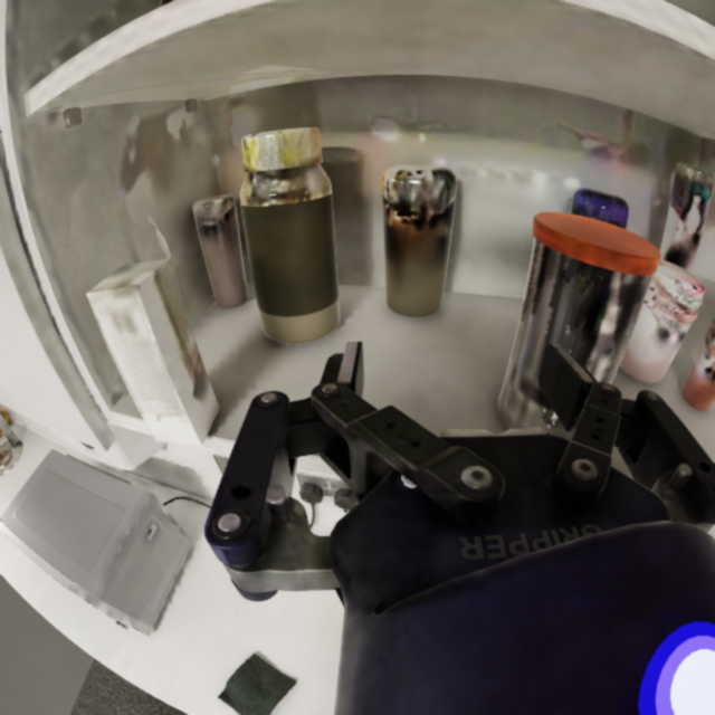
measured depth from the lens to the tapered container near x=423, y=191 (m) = 0.268
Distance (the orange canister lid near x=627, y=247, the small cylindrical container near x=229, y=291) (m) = 0.357
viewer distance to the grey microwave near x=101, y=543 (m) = 0.527
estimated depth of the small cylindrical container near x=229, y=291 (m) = 0.366
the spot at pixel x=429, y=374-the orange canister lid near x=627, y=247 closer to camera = orange canister lid near x=627, y=247
